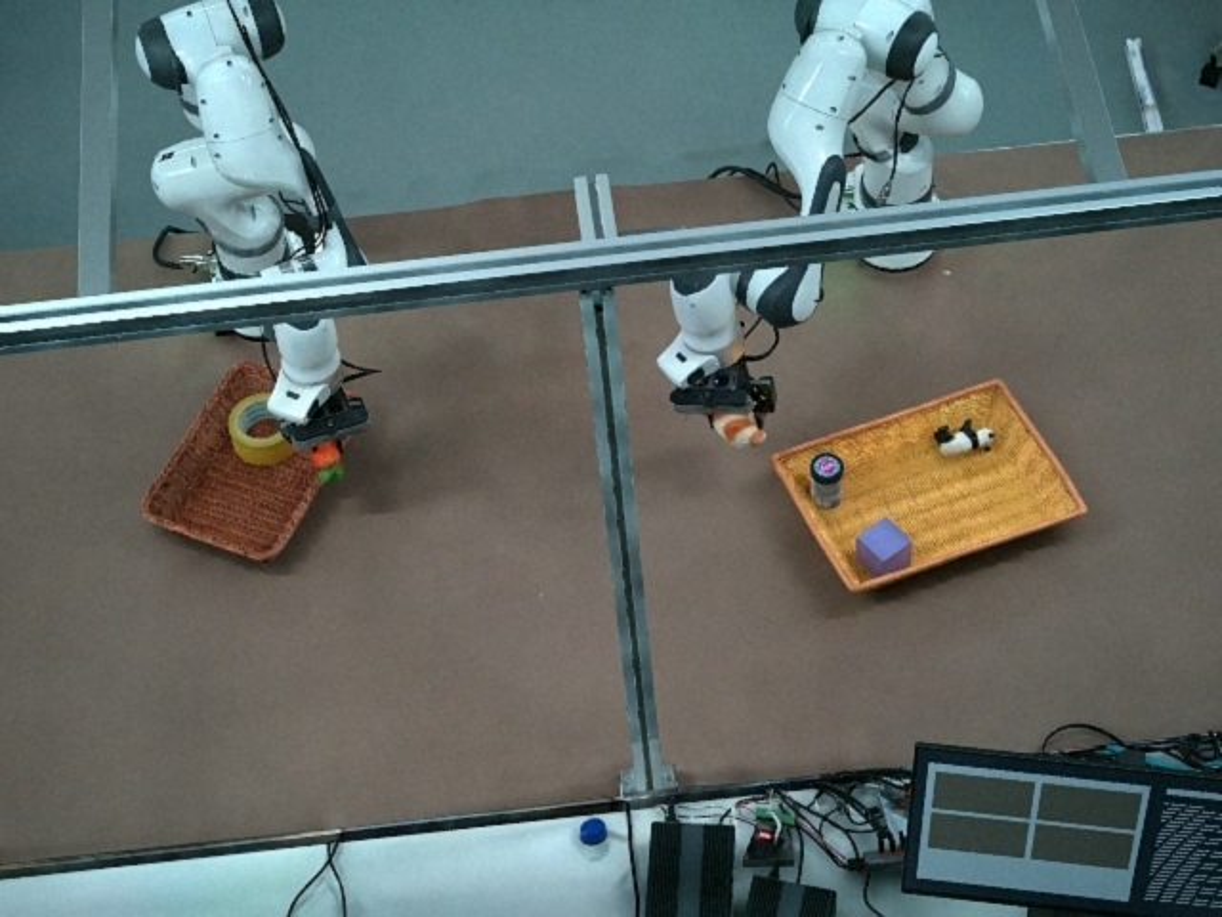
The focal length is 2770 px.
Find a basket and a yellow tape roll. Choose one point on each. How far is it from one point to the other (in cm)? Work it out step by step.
Basket: pixel (913, 476), depth ~ 432.7 cm
Yellow tape roll: pixel (268, 451), depth ~ 438.1 cm
Difference in the image plane ~ 101.7 cm
Depth difference = 438.1 - 432.7 = 5.4 cm
Total distance = sqrt(difference in the image plane**2 + depth difference**2) = sqrt(101.7**2 + 5.4**2) = 101.8 cm
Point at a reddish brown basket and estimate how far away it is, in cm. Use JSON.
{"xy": [268, 537], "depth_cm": 432.1}
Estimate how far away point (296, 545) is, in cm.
432.3
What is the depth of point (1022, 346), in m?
4.486
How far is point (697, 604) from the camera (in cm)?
421.5
